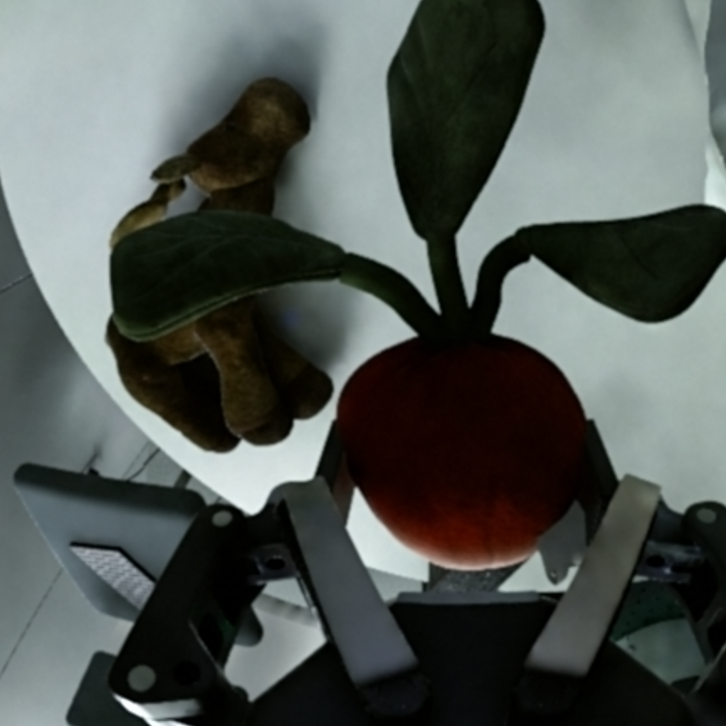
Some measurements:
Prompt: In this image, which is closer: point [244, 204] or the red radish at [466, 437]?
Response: the red radish at [466, 437]

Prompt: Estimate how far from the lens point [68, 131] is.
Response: 26.9 cm

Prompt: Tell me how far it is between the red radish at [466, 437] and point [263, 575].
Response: 6.5 cm

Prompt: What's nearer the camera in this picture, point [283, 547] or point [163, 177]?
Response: point [283, 547]

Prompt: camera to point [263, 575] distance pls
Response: 12.5 cm

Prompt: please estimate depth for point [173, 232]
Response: 14.1 cm

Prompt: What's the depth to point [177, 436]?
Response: 37.2 cm

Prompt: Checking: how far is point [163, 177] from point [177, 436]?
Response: 21.8 cm

